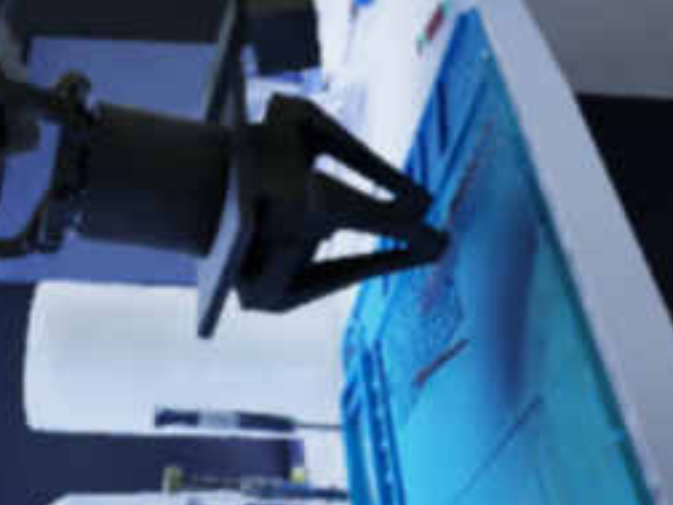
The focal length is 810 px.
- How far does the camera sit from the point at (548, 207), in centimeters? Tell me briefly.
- 29.6 centimetres from the camera.
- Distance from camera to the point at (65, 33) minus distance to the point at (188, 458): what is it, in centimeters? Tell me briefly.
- By about 31.3 centimetres.
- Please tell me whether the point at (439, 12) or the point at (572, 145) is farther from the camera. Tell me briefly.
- The point at (439, 12) sits farther back.
